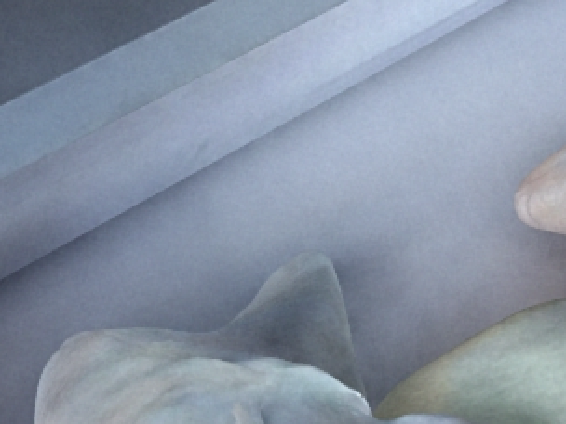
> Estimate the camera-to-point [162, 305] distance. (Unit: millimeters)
It's 401 mm away.
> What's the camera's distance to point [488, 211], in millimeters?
Estimated at 431 mm.
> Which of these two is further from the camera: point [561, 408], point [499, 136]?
Point [499, 136] is more distant.
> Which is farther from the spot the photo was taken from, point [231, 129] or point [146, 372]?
Point [231, 129] is further away.
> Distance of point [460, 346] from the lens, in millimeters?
Maybe 346 mm.
